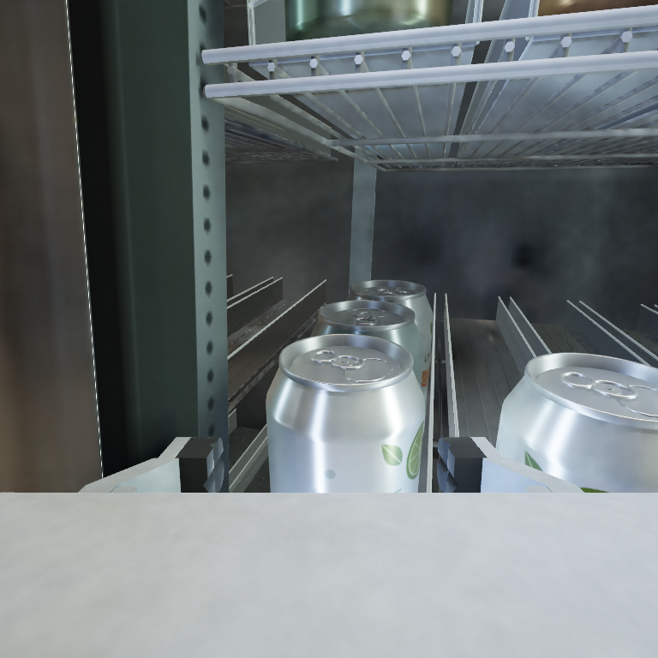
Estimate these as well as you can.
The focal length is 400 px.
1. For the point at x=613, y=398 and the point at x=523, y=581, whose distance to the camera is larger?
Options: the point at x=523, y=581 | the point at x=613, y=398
the point at x=613, y=398
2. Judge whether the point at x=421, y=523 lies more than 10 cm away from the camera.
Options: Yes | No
No
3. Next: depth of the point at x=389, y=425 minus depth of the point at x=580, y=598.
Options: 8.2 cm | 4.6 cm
8.2 cm
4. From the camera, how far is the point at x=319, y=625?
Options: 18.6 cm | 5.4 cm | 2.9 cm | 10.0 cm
5.4 cm
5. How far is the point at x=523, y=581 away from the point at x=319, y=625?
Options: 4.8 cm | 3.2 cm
3.2 cm
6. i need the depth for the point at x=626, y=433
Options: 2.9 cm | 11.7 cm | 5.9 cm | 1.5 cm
11.7 cm
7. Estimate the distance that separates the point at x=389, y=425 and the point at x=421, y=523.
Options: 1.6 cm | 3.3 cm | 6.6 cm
6.6 cm
